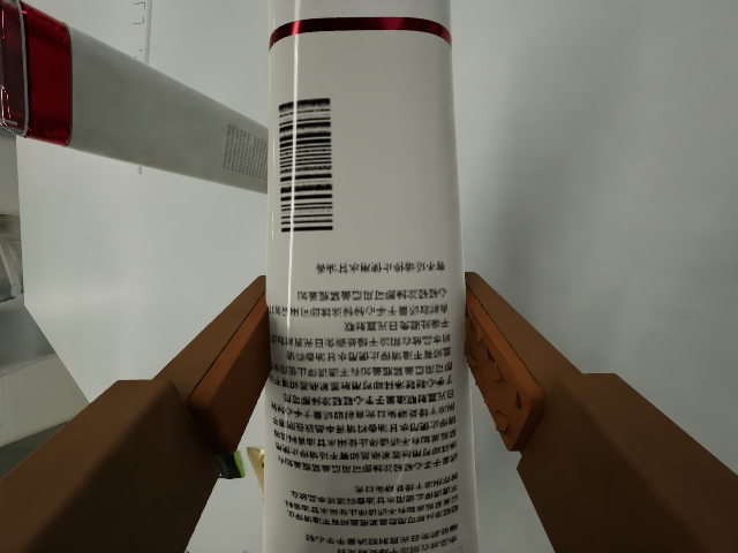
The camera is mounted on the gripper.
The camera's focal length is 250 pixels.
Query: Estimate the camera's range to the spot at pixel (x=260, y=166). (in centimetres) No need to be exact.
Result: ~14 centimetres
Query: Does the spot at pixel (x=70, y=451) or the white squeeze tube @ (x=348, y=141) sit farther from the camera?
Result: the white squeeze tube @ (x=348, y=141)
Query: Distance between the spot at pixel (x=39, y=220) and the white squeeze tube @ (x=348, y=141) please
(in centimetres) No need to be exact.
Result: ~82 centimetres
